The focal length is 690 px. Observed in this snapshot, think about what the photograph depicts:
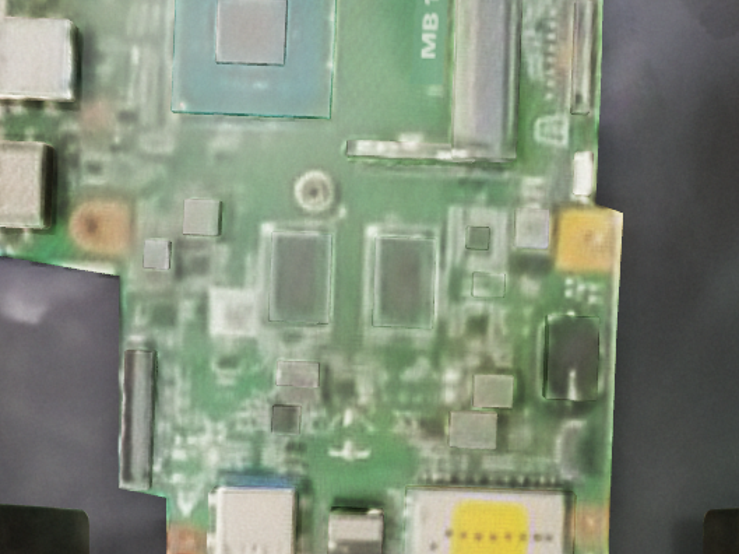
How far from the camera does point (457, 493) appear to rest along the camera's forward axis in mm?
117

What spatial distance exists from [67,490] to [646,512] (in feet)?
0.339

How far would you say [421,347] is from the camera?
120 mm

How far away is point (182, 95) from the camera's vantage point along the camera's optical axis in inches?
4.70

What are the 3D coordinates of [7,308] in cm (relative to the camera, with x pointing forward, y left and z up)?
(12.4, 6.4, -0.6)

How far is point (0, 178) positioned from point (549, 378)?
9.9cm

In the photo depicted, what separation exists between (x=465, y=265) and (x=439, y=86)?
3.1 cm

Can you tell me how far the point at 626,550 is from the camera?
121 mm

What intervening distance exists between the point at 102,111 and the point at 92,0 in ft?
0.063

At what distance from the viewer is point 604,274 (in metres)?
0.119

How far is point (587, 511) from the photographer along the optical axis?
0.119 m

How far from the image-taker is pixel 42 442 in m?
0.124

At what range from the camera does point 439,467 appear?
4.71 inches

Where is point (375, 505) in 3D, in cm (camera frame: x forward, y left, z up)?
(12.0, -0.1, -4.0)

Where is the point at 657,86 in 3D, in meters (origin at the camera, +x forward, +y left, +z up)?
(0.121, -0.051, 0.034)

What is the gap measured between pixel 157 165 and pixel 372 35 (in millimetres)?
44

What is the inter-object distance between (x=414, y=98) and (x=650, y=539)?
8.9 cm

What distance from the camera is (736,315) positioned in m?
0.121
